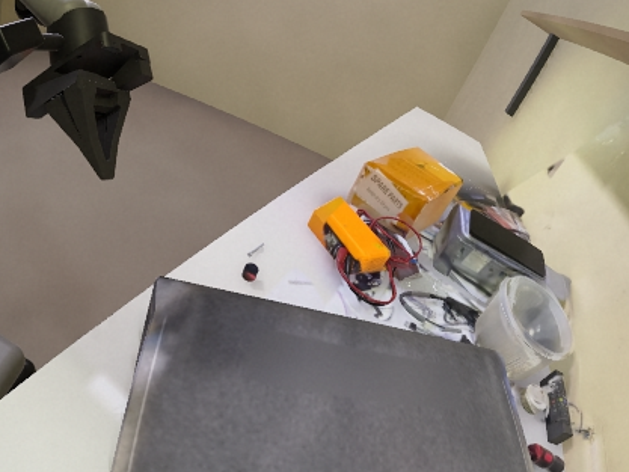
The depth of the orange multimeter at (350, 231) is 56.1 centimetres.
The depth of the whitish plastic tub at (537, 323) is 56.6 centimetres.
Relative to the camera, the orange box at (382, 190) sits at a depth of 62.7 centimetres.
In camera coordinates, the spot at pixel (364, 337) has a depth of 33.9 centimetres.
From the viewpoint of this photo, the spot at pixel (383, 433) is 27.2 centimetres away.
